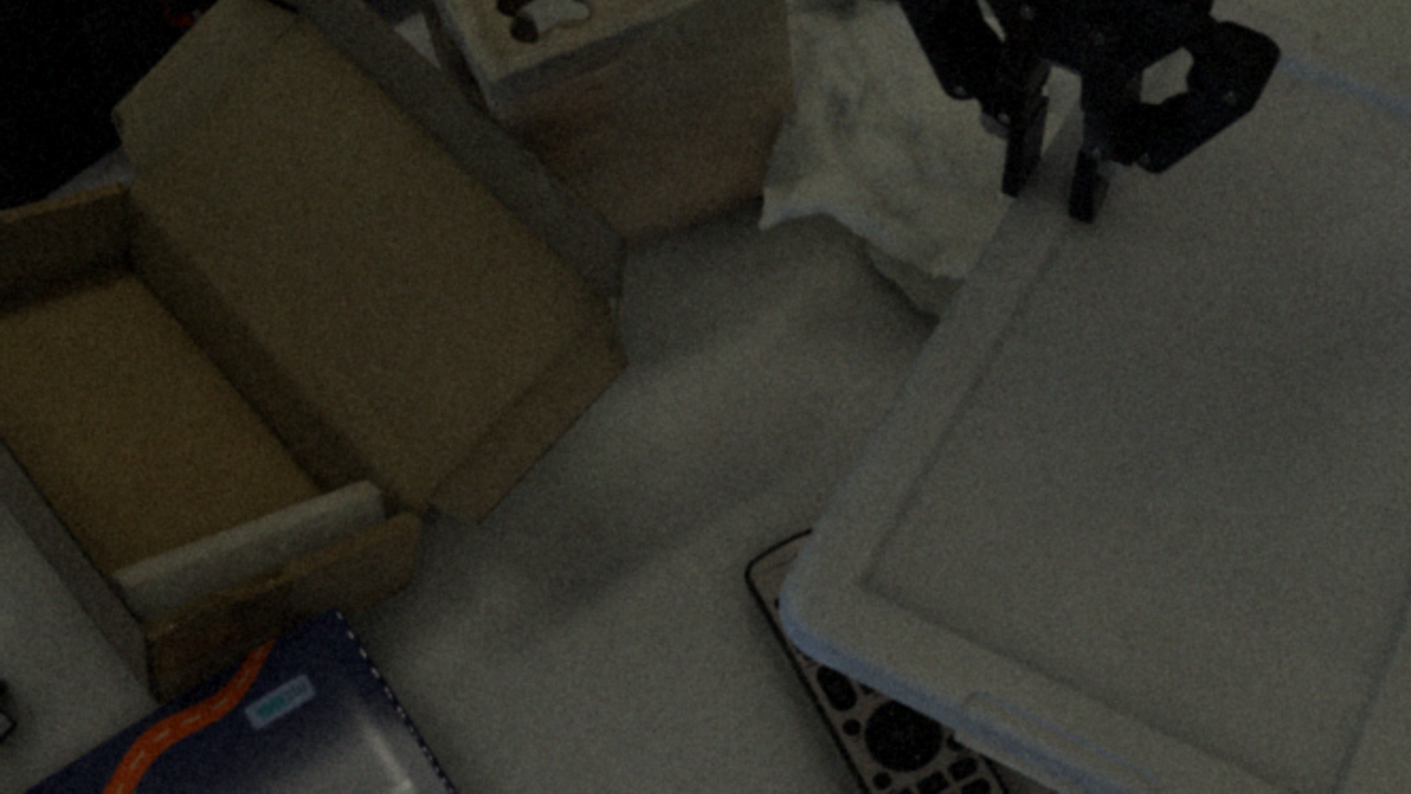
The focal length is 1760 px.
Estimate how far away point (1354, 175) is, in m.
0.667
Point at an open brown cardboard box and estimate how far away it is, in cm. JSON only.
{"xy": [186, 352], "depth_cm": 84.1}
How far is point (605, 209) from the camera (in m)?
0.840
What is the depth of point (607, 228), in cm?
73.1
